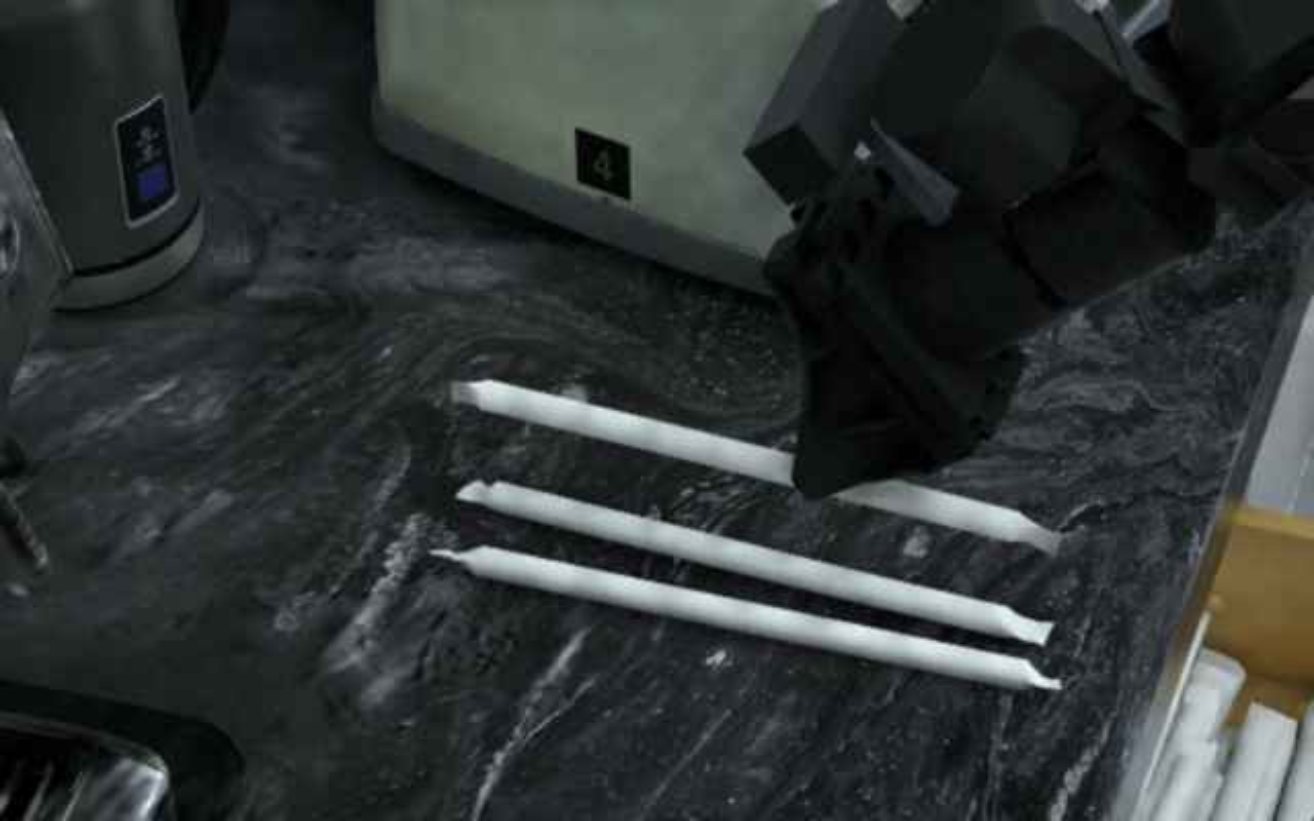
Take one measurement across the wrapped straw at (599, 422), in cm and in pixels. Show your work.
Real size ≈ 13.6 cm
Endpoints: (451, 386), (792, 470)
Size in pixels = √((792 − 451)² + (470 − 386)²) = 351 px
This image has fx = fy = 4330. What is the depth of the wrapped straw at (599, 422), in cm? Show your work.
Distance = focal length × real size ÷ size in pixels = 4330 × 13.6 ÷ 351 = 167.8 cm
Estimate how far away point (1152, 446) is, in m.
1.672
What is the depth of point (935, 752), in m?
1.547
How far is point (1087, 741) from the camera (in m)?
1.549
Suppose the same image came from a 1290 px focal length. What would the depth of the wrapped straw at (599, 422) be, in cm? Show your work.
Distance = focal length × real size ÷ size in pixels = 1290 × 13.6 ÷ 351 = 50.0 cm
